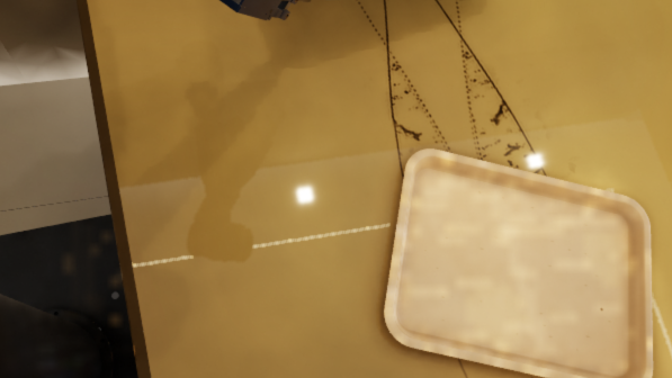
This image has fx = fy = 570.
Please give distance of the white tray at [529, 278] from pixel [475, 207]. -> 3.9 inches
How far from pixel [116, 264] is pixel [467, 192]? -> 24.4 inches
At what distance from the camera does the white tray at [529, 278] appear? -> 26.2 inches
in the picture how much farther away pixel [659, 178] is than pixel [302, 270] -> 5.0 inches
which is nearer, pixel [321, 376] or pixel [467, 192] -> Pixel [321, 376]
